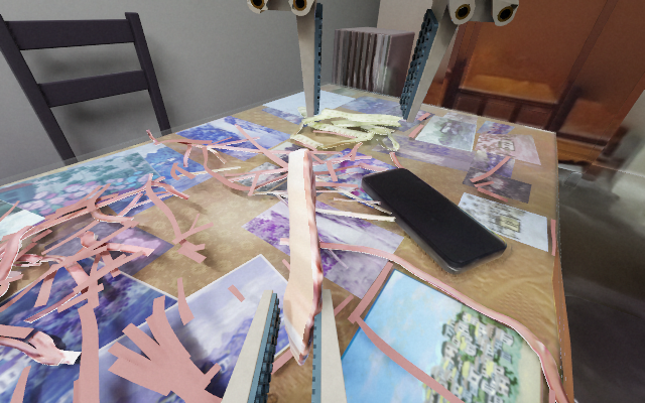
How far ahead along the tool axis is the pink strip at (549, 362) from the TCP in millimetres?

Something like 40 millimetres.

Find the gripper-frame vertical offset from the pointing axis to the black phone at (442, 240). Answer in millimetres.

The gripper's vertical error to the black phone at (442, 240), expressed in its own frame, is 54 millimetres down.

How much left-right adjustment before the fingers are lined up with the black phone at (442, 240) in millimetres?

Roughly 138 millimetres to the right for the black phone at (442, 240).

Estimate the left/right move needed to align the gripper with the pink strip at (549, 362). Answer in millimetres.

Maybe 183 millimetres to the right.

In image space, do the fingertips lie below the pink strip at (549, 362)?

No.

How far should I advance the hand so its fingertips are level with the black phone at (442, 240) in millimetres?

147 millimetres more.

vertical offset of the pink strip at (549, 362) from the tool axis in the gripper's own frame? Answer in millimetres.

The TCP, moving up or down in the end effector's frame to center on the pink strip at (549, 362), needs to go 94 millimetres down.

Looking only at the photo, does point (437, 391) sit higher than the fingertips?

No.

